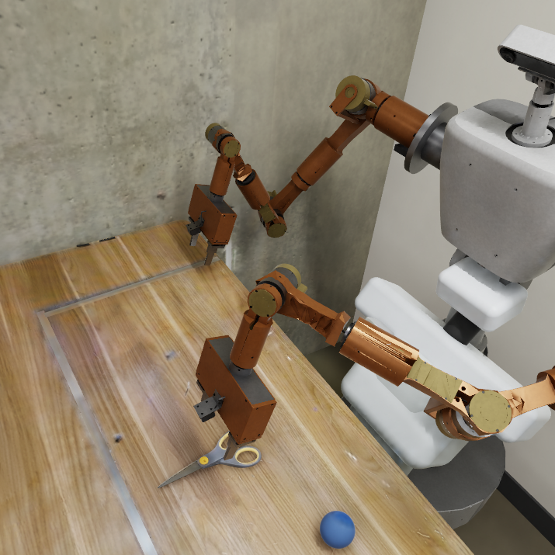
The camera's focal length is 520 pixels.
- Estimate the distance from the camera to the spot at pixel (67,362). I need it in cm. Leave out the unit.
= 109.1
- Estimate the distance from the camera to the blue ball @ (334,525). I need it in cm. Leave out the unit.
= 80.3
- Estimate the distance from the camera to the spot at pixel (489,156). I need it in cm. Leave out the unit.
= 99.5
